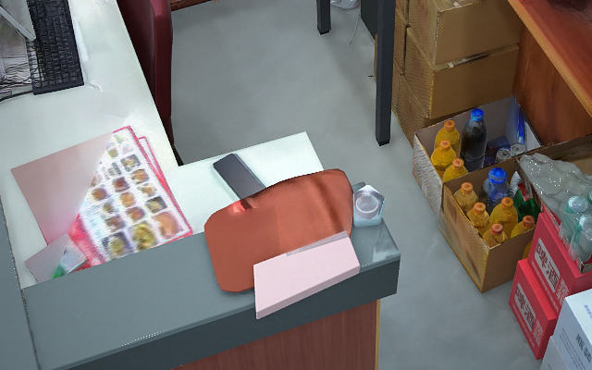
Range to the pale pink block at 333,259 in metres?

2.19

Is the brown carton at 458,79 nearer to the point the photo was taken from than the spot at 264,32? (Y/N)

Y

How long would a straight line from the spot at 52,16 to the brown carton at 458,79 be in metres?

1.31

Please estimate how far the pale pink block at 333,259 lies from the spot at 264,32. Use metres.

2.15

